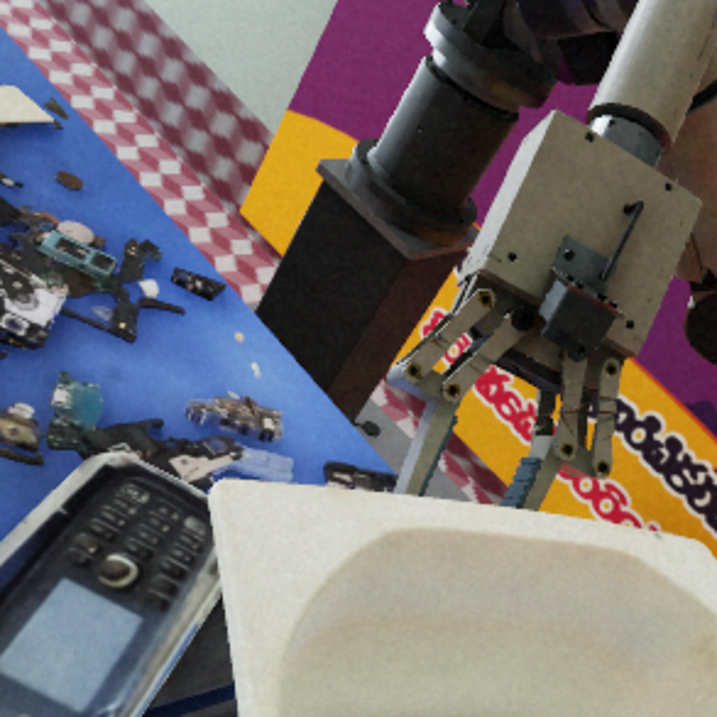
what is distance of the surface at (683,11) to the camera
Answer: Close to 384 millimetres.
Need depth of the keypad phone at (67,593) from the camera.
Answer: Roughly 282 millimetres.
So how far away from us is the surface at (537,583) in this picture?
Answer: 288 millimetres or so.
What's the straight distance from the keypad phone at (67,593) over to the surface at (605,544)?
Answer: 177 millimetres or so.
Tell me how far into the scene the surface at (255,612) sits, measured from the camera.
Answer: The camera is 207 millimetres from the surface at (255,612).
Tell me the distance between the surface at (698,312) and the surface at (351,637).
Answer: Just about 396 millimetres.
Which lies at the greater depth: the surface at (698,312) or the surface at (351,637)?
Answer: That's the surface at (698,312).
Between the surface at (436,615) and the surface at (683,11), what's the distance?
Answer: 294 millimetres
